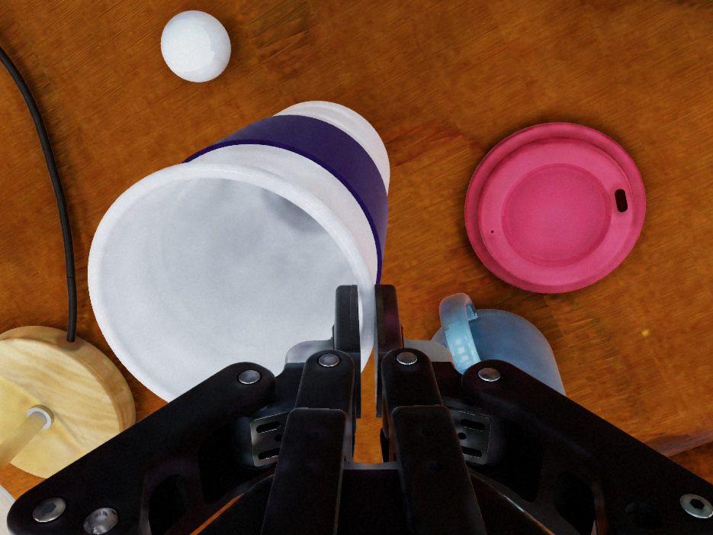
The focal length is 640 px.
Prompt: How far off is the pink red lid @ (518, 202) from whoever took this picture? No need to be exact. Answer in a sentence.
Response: From where the picture was taken, the pink red lid @ (518, 202) is about 0.34 metres away.

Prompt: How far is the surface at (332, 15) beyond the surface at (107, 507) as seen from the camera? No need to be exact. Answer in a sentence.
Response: Relative to the surface at (107, 507), the surface at (332, 15) is further back by 0.24 metres.

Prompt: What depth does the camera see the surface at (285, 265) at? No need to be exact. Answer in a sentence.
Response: The camera is separated from the surface at (285, 265) by 0.30 metres.

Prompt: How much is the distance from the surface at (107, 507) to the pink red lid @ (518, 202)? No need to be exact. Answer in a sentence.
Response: The distance of the surface at (107, 507) from the pink red lid @ (518, 202) is about 0.28 metres.

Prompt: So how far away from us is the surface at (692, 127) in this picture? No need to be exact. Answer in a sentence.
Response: Seen from the camera, the surface at (692, 127) lies at a depth of 0.34 metres.

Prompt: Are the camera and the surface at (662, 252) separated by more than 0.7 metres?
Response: no

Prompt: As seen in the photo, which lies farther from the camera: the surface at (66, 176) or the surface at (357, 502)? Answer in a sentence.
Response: Of the two, the surface at (66, 176) and the surface at (357, 502), the farther is the surface at (66, 176).

